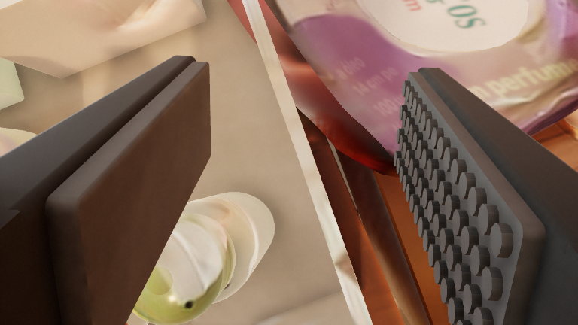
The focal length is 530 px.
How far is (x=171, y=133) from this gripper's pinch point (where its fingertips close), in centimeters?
3.6

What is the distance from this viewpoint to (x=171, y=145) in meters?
0.08

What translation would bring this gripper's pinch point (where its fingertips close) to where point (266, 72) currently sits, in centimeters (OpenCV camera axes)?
(-1.4, -3.5, 15.5)

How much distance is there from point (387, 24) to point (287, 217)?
10.3 cm

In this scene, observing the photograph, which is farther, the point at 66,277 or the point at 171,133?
the point at 171,133

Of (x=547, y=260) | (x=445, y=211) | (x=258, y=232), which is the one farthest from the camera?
(x=258, y=232)

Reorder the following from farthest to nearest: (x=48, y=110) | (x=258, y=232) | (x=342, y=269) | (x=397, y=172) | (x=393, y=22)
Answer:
1. (x=48, y=110)
2. (x=393, y=22)
3. (x=258, y=232)
4. (x=342, y=269)
5. (x=397, y=172)

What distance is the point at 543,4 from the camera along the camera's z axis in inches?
8.68

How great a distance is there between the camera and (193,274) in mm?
140

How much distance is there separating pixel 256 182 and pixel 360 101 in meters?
0.07

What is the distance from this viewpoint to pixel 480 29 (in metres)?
0.23

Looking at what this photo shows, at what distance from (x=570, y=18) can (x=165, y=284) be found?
0.19 m

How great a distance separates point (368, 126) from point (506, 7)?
7.7 cm

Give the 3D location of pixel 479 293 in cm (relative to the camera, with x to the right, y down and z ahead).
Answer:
(2.0, 1.4, 5.6)

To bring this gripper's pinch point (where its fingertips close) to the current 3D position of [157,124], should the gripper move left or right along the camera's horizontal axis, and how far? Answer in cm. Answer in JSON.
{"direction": "left", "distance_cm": 2.0}

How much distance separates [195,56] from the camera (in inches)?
10.43

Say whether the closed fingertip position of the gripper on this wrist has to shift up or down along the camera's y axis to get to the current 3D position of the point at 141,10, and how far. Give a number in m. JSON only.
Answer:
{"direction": "up", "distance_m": 0.054}

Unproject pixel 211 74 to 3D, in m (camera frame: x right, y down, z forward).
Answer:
(-0.038, -0.044, 0.264)

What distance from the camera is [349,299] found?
6.15 inches

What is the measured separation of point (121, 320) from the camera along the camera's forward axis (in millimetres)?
60

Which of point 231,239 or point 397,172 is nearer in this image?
point 397,172

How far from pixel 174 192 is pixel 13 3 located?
0.444 feet

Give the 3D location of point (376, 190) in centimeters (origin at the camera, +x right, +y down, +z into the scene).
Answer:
(9.4, 3.0, 56.7)

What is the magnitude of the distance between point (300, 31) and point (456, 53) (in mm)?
70

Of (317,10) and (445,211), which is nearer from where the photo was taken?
(445,211)

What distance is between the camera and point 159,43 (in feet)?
0.87

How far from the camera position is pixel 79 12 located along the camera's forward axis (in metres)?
0.20
